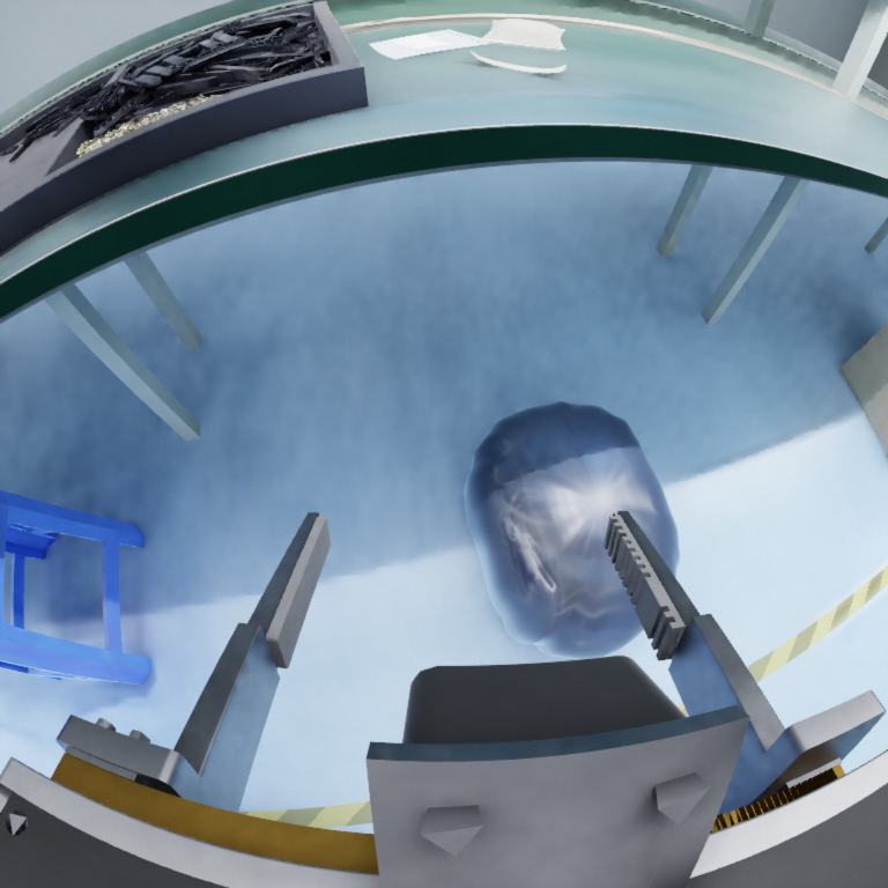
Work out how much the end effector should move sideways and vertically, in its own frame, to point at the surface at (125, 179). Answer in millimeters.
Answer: 222 mm left and 162 mm up
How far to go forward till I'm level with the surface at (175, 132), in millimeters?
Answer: 142 mm
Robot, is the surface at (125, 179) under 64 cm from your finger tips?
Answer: yep
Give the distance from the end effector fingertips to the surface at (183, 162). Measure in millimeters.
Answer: 289 mm
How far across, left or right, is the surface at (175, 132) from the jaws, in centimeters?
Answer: 18 cm left
